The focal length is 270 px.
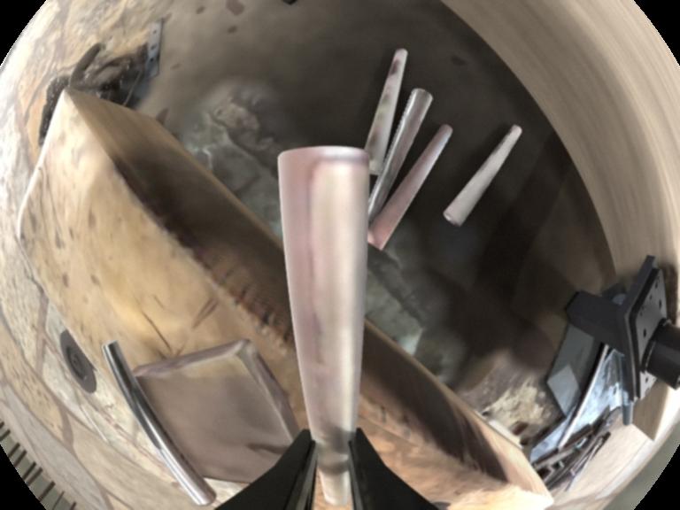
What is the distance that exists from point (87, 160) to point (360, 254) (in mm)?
221

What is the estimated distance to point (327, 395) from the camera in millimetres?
72

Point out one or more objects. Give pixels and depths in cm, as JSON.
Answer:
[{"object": "pale pink tapered rod", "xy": [382, 234], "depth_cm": 26.6}]

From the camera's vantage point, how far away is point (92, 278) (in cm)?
14.7

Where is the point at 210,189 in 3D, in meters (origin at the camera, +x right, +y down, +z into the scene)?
(-0.127, -0.064, 0.236)

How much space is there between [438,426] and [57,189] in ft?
1.333

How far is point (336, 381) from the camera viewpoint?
0.070m

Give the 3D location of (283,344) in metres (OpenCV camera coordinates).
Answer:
(-0.033, 0.053, 0.150)

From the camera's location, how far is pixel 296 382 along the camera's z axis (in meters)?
0.150

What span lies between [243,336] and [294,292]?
9.8cm

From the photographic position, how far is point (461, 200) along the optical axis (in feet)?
0.861

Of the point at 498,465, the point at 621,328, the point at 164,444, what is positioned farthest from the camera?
the point at 498,465

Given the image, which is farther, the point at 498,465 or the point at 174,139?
the point at 174,139

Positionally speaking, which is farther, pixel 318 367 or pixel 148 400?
pixel 148 400

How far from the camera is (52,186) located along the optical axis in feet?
0.452

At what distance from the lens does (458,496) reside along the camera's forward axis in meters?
0.176

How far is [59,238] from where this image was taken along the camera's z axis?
144 millimetres

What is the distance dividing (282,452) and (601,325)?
1.262 ft
